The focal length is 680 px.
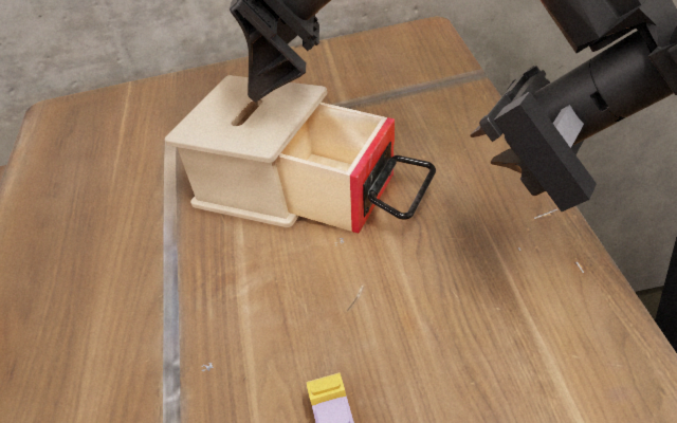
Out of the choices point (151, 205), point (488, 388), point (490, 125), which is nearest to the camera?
point (490, 125)

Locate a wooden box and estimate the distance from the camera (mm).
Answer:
(239,166), 793 mm

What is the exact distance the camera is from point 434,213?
80.7cm

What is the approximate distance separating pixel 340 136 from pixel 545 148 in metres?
0.390

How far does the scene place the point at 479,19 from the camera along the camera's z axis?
120.1cm

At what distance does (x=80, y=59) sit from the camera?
1.140 metres

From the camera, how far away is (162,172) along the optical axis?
0.950 meters

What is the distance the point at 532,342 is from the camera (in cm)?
65.1

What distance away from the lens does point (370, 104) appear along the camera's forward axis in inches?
39.54

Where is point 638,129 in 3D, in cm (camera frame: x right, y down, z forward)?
(62.6, -17.1, 141.0)

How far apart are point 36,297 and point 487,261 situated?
0.524 metres

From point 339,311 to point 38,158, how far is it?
0.583 m

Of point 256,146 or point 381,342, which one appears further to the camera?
point 256,146

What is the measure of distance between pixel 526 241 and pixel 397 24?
571 mm

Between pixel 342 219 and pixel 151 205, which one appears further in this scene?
pixel 151 205

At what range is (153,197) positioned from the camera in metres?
0.910

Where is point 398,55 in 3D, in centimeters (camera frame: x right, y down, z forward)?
(9.7, -25.4, 110.0)

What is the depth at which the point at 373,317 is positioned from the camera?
2.301 feet
